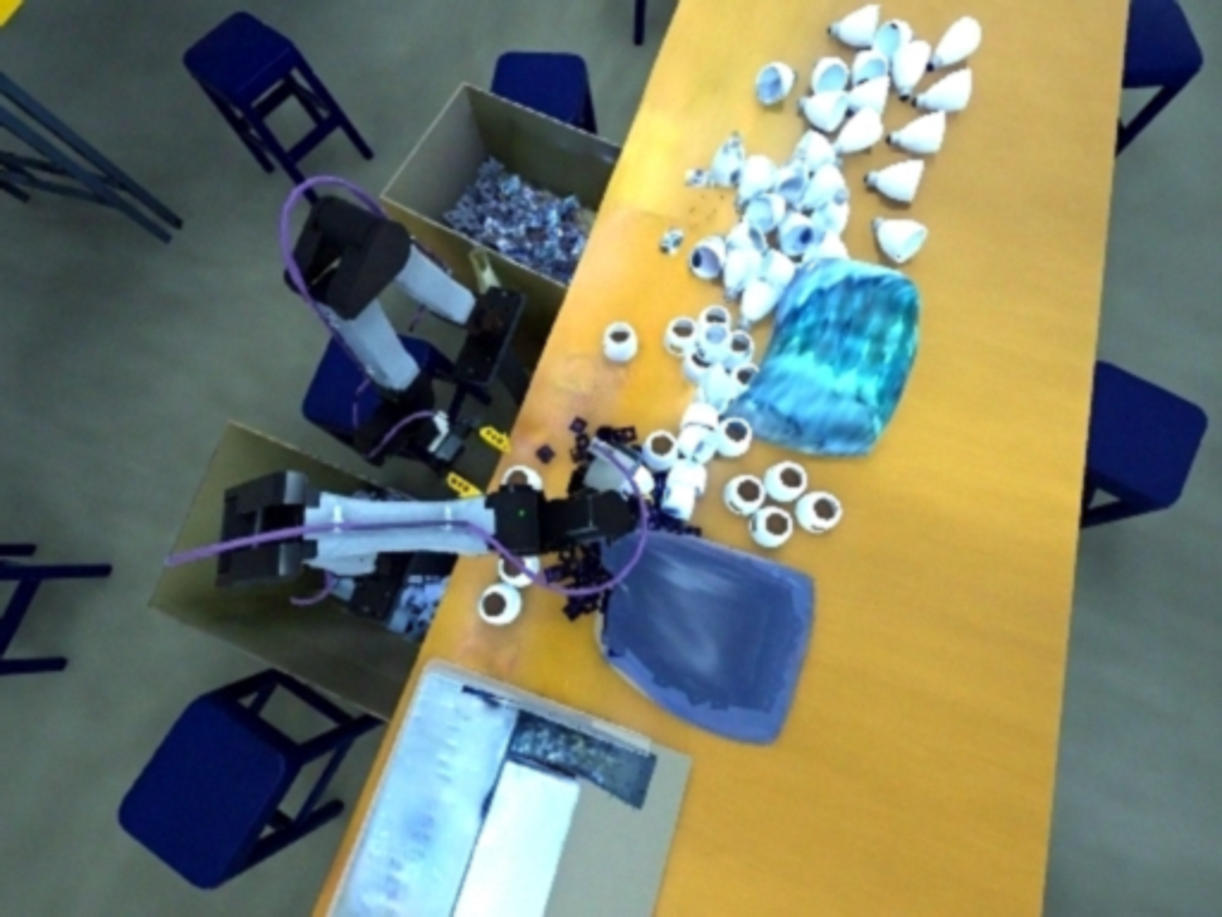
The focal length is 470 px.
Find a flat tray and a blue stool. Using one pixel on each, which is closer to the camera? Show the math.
Flat tray: at (414, 837), depth ≈ 71.1 cm
Blue stool: at (244, 755), depth ≈ 103.0 cm
Compare the depths: 71.1 < 103.0
Closer: flat tray
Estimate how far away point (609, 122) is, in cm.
198.9
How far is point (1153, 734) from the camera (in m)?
1.35
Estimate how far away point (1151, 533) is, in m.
1.48
